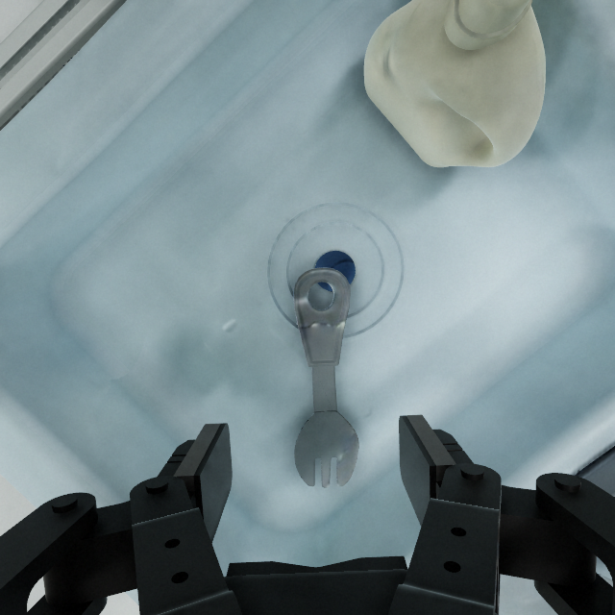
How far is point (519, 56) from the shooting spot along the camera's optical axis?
112mm

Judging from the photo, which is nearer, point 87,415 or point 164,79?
point 164,79

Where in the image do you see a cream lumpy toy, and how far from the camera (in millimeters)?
(447, 89), 120 millimeters

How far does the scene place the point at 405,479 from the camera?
0.471 ft

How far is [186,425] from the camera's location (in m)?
0.21

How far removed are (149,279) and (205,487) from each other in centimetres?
11.1

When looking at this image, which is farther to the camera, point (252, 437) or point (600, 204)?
point (252, 437)

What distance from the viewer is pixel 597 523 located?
0.09 m

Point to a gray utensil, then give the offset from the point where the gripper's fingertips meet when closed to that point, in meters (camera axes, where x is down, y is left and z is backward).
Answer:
[323, 334], offset (-0.034, -0.005, -0.058)

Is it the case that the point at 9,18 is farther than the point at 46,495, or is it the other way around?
the point at 9,18

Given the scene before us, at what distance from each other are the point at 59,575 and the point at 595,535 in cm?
10.5

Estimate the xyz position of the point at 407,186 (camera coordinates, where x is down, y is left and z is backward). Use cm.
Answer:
(-5.0, -4.2, -19.7)

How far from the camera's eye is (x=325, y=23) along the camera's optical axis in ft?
0.58

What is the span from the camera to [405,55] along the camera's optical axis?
0.12m

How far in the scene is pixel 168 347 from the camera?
0.686 ft

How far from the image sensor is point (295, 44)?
17.7 cm

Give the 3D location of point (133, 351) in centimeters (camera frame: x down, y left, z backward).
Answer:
(1.9, 7.8, -20.9)

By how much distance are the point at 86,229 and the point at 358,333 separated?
12.0cm

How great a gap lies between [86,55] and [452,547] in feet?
0.49
